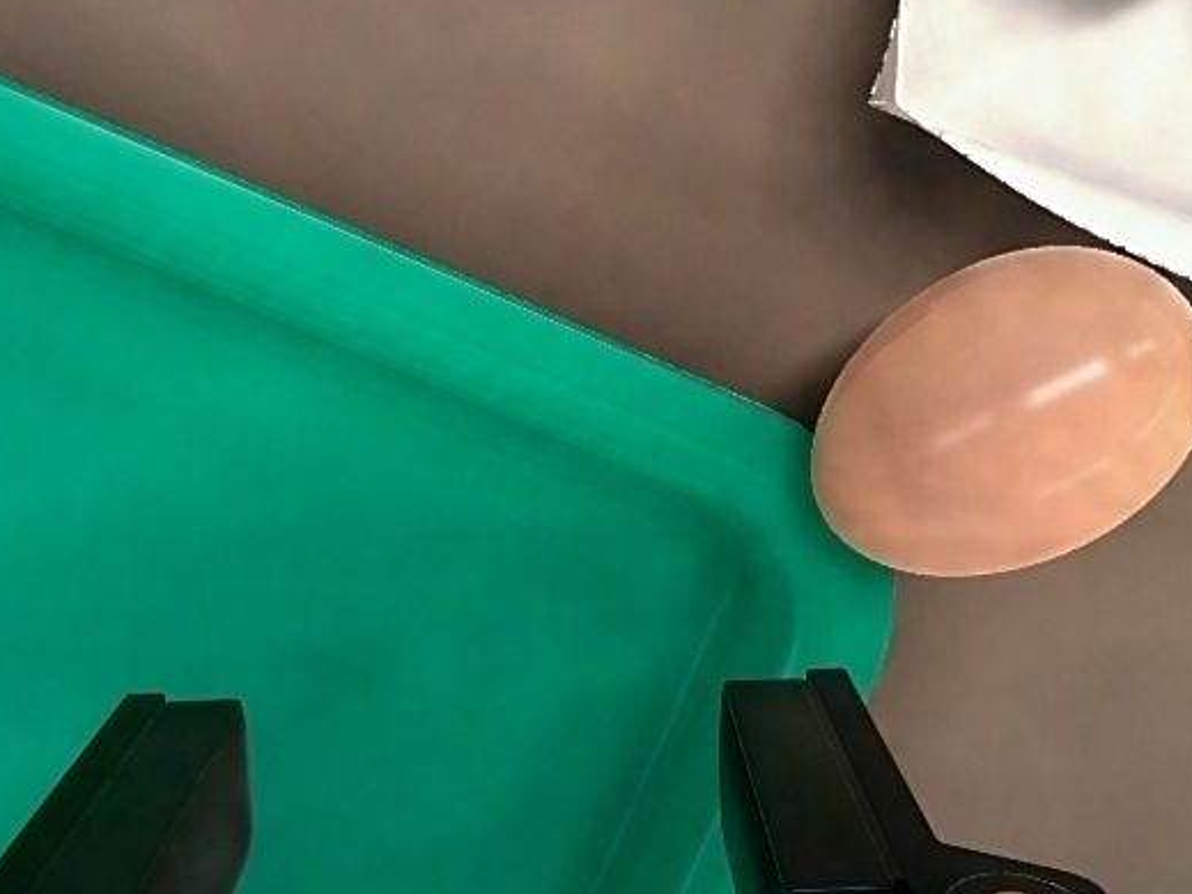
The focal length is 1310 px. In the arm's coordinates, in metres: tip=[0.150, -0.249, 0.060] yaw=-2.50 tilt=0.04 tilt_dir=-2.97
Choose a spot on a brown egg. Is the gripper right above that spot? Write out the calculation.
Brown egg: at (1014, 451)
Going straight down, the gripper lands at: (490, 574)
Offset right in the image ≈ 0.070 m
Offset up in the image ≈ 0.032 m
Image right, in the arm's axes = (cos(yaw), sin(yaw)) = (cos(-2.50), sin(-2.50)) = (-0.801, -0.598)
Image up, in the arm's axes = (-sin(yaw), cos(yaw)) = (0.598, -0.801)
Move = offset right × image right + offset up × image up = 0.070 × (-0.801, -0.598) + 0.032 × (0.598, -0.801) = (-0.037, -0.067) m
Target = tip + move = (0.150, -0.249) + (-0.037, -0.067) = (0.113, -0.316) m
Length of the move = √((-0.037)² + (-0.067)²) = 0.077 m
Lined up (within 0.02 m)? 0.077 ≥ 0.02, so no
